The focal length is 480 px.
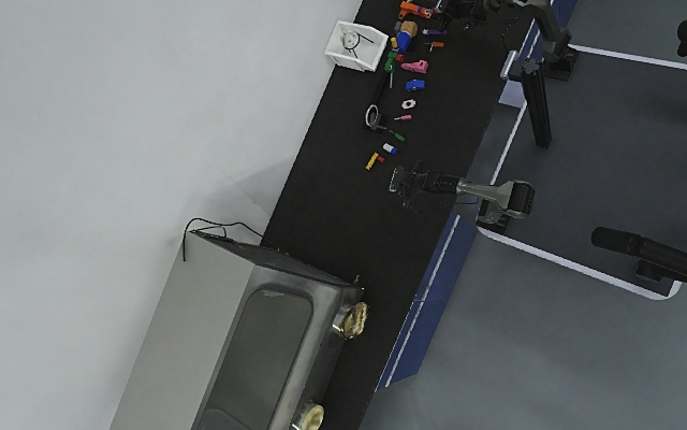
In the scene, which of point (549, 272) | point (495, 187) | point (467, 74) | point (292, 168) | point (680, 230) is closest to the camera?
point (495, 187)

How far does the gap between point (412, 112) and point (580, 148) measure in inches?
25.15

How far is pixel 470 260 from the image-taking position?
8.110 ft

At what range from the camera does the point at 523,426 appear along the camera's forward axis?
7.332 feet

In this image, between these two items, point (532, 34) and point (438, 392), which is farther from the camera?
point (438, 392)

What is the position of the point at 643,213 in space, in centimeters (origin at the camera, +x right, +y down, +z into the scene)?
(97.0, -0.5, 153.9)

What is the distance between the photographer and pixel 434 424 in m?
2.409

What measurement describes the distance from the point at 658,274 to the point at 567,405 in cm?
109.1

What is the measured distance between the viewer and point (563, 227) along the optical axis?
163.5cm

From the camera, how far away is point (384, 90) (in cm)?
201.2

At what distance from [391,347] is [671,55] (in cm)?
189.8

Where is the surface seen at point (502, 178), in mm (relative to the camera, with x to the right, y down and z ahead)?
(586, -132, 1750)

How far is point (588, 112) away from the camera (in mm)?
1663

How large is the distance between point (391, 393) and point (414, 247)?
107.8 cm

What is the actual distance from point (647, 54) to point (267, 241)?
2.010 meters

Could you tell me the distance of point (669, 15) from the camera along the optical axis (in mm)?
2271

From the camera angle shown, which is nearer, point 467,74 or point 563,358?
point 467,74

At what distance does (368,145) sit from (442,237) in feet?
1.598

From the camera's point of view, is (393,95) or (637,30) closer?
(393,95)

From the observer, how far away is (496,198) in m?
1.333

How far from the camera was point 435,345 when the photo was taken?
8.119ft

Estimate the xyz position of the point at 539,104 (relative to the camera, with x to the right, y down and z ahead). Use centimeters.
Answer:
(54.9, -30.8, 133.4)

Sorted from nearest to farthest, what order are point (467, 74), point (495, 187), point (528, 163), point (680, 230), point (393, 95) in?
point (495, 187), point (680, 230), point (528, 163), point (467, 74), point (393, 95)
